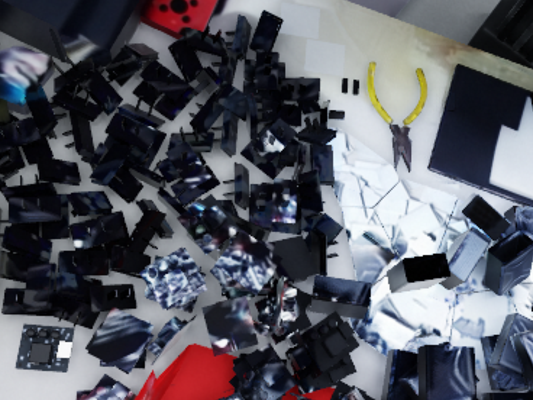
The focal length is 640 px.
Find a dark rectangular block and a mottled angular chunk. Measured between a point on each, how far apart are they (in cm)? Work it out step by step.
Dark rectangular block: at (70, 287), depth ≈ 53.5 cm
Mottled angular chunk: at (251, 254), depth ≈ 52.5 cm
Gap across the image ≈ 15.6 cm
Depth gap = 53.5 − 52.5 = 1.0 cm
Total distance = √(gap across the image² + depth gap²) = √(15.6² + 1.0²) = 15.6 cm
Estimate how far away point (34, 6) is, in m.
0.563
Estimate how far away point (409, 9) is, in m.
1.330
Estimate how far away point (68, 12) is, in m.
0.571
